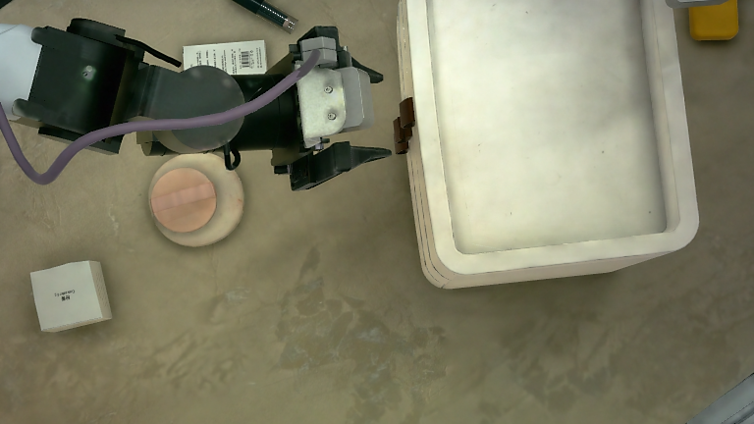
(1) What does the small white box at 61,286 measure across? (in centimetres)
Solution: 7 cm.
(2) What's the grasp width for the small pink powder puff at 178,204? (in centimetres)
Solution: 6 cm.
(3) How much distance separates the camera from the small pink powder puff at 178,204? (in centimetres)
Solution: 126 cm.
